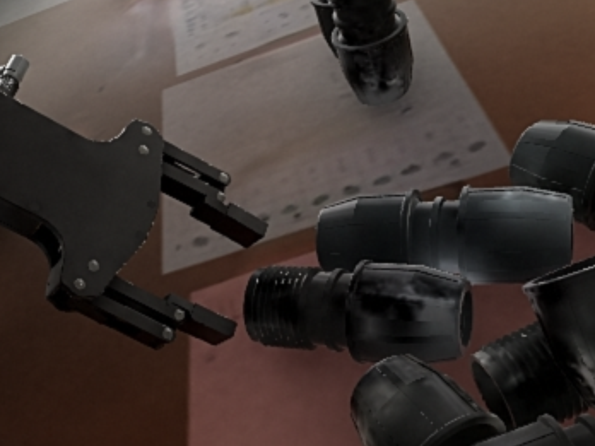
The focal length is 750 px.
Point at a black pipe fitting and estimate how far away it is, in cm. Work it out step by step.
Location: (298, 315)
Edges: (243, 311), (473, 311)
Size in pixels = 473 - 243 = 230 px
Real size ≈ 10.2 cm
Depth = focal length * real size / size in pixels = 750 * 10.2 / 230 = 33.3 cm
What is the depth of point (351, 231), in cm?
34.8
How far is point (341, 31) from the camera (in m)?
0.45
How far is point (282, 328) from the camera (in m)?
0.34
